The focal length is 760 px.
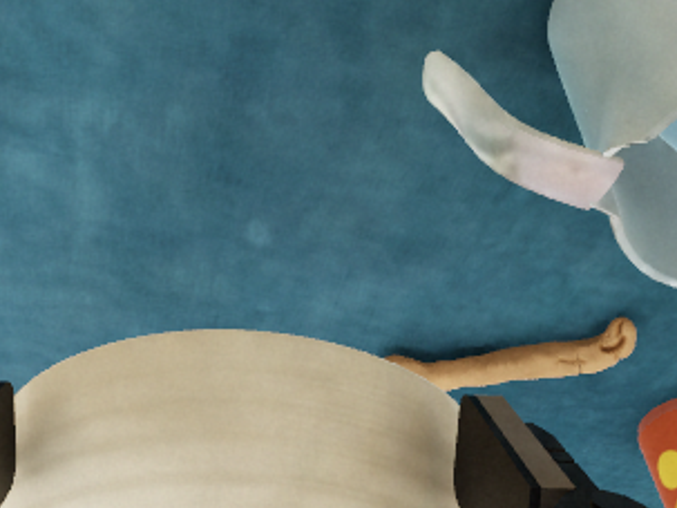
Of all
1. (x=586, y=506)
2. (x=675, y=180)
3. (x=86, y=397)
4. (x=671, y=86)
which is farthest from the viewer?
(x=675, y=180)

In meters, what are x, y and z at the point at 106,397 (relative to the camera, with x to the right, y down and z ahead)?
(-0.044, 0.027, 0.140)

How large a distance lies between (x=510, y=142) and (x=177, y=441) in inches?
4.90

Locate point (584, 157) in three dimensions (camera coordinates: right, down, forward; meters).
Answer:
(0.063, -0.025, 0.205)

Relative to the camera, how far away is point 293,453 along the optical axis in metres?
0.14

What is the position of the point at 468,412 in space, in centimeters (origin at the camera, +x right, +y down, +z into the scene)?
(2.4, 2.9, 14.5)

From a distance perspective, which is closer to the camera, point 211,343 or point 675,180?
point 211,343

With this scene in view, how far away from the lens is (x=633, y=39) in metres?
0.22

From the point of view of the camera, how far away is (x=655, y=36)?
21.6 centimetres

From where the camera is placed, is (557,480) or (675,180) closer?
(557,480)

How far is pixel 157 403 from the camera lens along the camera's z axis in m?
0.14

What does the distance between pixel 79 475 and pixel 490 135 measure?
141 millimetres

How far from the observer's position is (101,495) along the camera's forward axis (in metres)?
0.13

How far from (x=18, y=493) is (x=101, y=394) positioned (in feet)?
0.09

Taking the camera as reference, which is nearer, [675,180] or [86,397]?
[86,397]

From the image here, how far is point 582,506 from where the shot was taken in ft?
0.35

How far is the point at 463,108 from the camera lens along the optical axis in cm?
23.1

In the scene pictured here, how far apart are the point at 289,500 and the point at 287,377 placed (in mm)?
22

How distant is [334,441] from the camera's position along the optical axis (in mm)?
139

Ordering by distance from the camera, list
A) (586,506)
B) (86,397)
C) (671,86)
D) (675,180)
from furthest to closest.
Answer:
(675,180)
(671,86)
(86,397)
(586,506)

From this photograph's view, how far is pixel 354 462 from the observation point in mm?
139

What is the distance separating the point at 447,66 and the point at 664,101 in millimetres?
67

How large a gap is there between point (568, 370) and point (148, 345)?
303 mm
